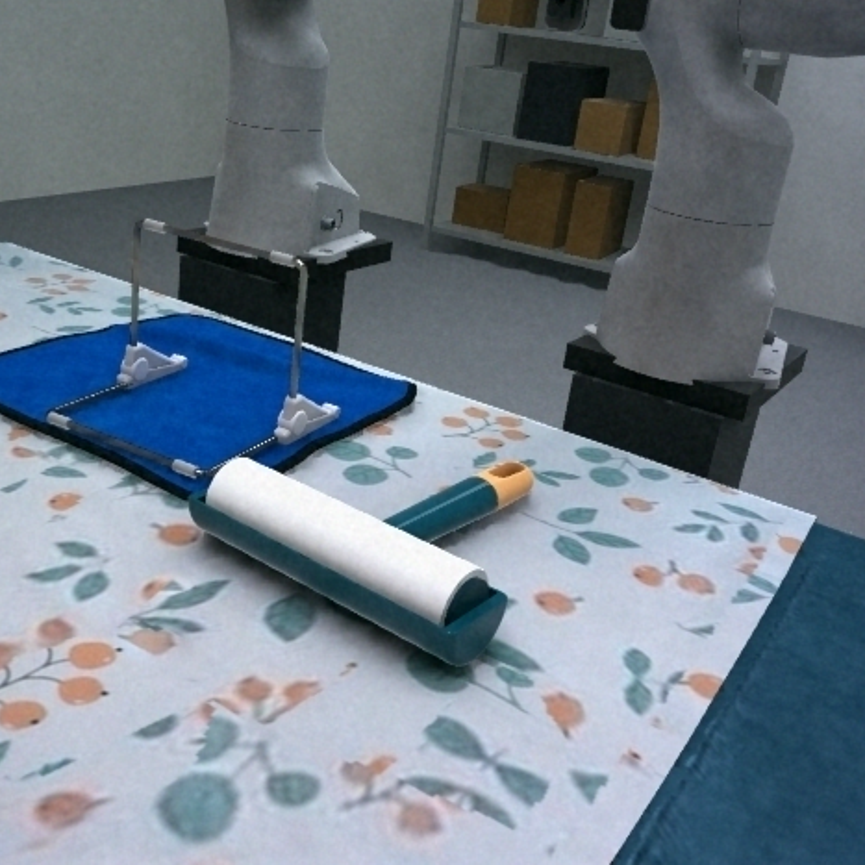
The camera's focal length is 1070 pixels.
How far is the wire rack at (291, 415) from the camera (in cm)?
73.5
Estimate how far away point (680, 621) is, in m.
0.60
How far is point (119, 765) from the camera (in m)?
0.44
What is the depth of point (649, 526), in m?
0.70
